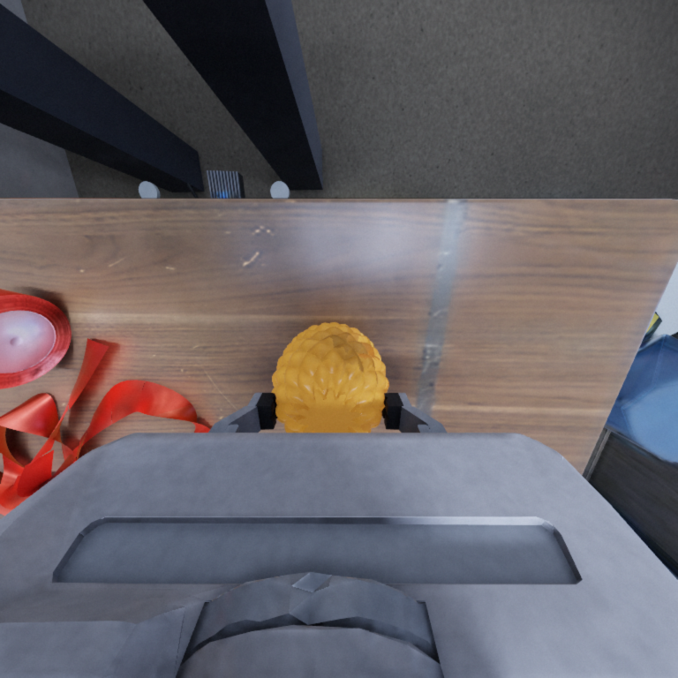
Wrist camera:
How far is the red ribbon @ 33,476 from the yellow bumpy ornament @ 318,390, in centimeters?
It comes to 39.5 centimeters.
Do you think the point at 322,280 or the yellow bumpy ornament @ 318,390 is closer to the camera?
Closer: the yellow bumpy ornament @ 318,390
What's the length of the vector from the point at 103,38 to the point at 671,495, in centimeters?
Roughly 294.3 centimeters.
